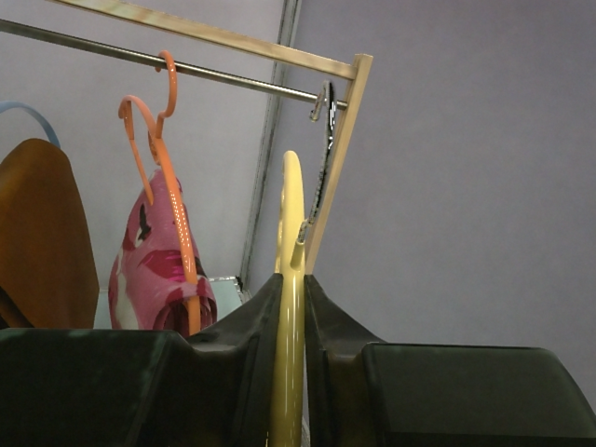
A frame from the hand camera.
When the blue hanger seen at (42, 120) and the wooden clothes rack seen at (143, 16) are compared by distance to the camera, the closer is the wooden clothes rack.
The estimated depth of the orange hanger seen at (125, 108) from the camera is 46.0 centimetres.
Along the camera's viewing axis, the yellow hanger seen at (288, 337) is 11.9 centimetres out.
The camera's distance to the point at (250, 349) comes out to 6.8 centimetres.
